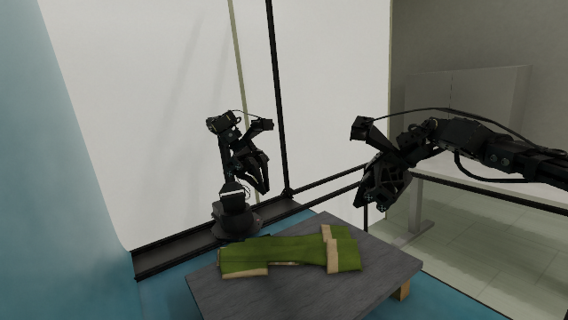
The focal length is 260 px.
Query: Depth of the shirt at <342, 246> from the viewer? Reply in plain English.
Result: About 69.1 cm.
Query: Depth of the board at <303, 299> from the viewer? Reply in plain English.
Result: About 57.2 cm.
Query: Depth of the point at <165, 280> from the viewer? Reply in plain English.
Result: About 82.4 cm.
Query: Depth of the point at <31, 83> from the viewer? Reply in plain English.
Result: About 39.4 cm.
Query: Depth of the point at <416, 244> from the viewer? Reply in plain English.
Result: About 199.4 cm.
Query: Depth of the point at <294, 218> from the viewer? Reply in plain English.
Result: About 111.3 cm.
